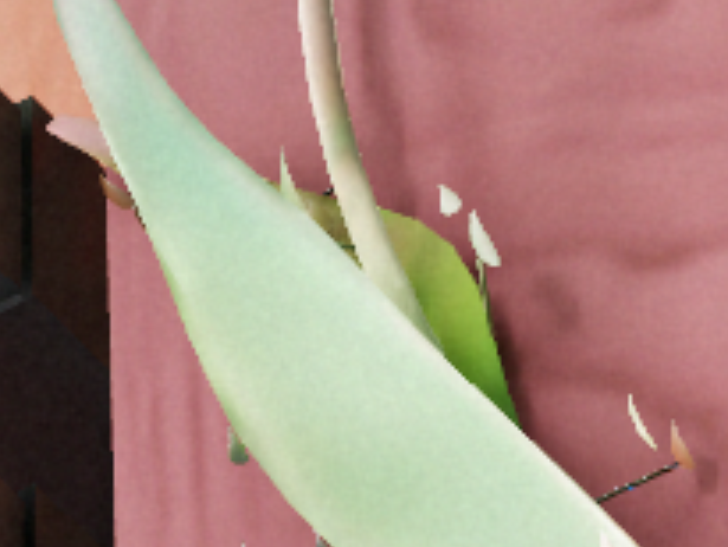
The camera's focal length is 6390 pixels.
The spot at pixel (83,506) sits 1131 mm from the camera.
From the look of it, the spot at pixel (360,115) is 759 mm from the camera.
Along the camera's viewing axis, the spot at pixel (342,51) is 768 mm out.
The range from the camera to the spot at pixel (207,58) is 783 mm.
